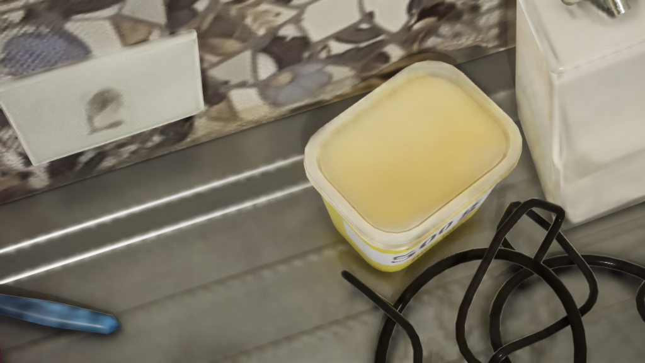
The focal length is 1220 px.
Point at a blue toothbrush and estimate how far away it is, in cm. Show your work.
Pixel: (75, 314)
Opposite edges: (57, 327), (62, 303)
Size in the image = sqrt((62 - 57)^2 + (327 - 303)^2) = 25 px
Physical size: about 1.5 cm
Distance from the camera = focal length * physical size / size in the image = 1220 * 1.5 / 25 = 73.2 cm
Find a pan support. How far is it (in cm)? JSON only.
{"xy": [515, 256], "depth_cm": 71.0}
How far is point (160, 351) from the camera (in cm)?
75.3
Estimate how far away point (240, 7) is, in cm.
69.3
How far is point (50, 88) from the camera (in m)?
0.683
